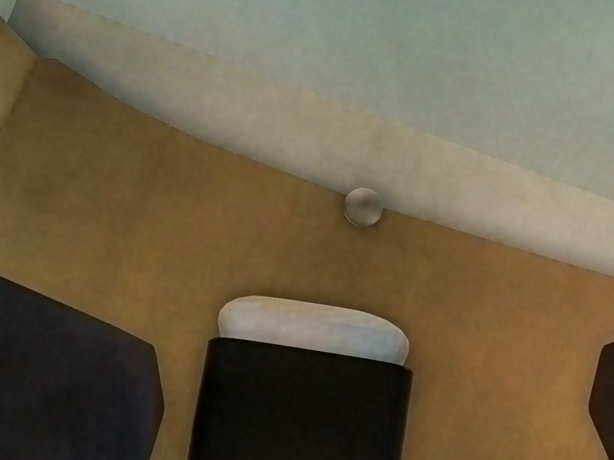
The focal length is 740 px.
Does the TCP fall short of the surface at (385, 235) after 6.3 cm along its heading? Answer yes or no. No.
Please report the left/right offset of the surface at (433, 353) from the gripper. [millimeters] Right: 11 mm.
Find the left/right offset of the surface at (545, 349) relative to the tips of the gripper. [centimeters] Right: 3.1 cm.
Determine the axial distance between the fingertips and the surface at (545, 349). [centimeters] 2.2 cm.
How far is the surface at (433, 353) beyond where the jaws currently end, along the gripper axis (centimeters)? 2.1 cm.
